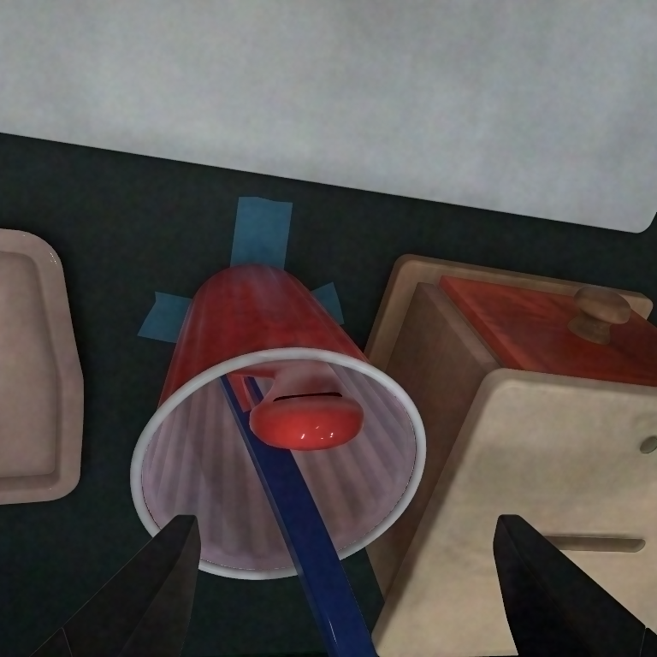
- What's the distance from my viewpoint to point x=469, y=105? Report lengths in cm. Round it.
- 28cm.
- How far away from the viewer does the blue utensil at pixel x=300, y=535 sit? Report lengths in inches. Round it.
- 9in.
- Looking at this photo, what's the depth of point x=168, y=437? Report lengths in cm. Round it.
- 25cm.
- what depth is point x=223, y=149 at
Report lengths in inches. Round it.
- 11in.
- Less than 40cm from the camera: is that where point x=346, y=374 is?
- Yes.
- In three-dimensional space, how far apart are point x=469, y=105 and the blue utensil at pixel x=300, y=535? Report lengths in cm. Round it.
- 19cm.
